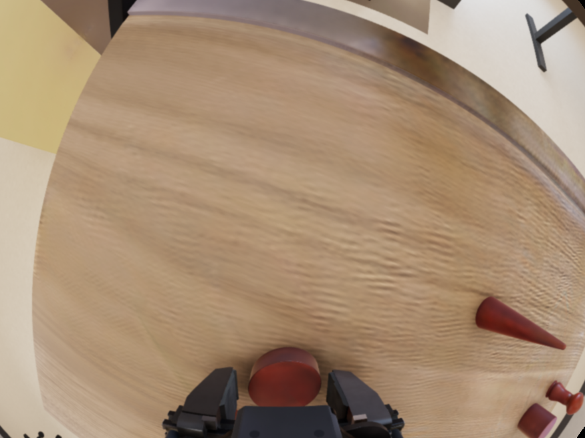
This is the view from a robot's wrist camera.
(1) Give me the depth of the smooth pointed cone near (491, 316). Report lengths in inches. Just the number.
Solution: 4.9
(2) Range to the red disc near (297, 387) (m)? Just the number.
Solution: 0.118
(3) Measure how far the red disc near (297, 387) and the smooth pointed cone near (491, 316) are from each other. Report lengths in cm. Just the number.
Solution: 13.2
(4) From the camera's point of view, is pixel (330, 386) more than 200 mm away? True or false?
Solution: false
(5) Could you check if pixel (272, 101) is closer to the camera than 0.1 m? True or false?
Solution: false
